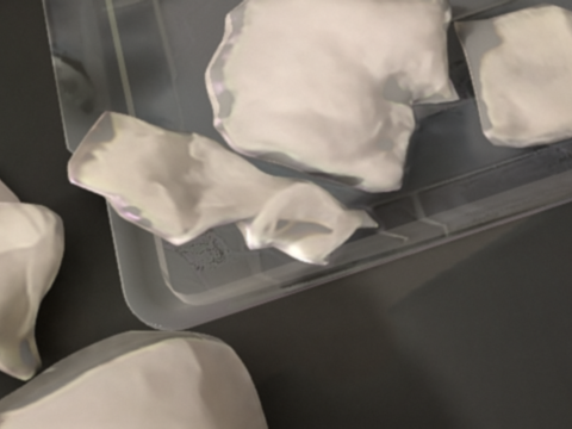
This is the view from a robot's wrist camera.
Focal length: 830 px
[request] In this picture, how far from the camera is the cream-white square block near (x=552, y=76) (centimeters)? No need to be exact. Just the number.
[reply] 36
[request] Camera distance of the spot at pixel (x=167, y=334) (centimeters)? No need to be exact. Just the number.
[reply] 32
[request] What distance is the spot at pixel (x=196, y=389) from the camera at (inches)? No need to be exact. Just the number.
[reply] 12
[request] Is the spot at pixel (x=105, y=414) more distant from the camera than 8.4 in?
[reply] yep
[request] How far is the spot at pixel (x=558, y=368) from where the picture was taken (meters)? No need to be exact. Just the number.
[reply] 0.35
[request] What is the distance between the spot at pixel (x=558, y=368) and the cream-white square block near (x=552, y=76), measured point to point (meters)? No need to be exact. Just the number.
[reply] 0.13
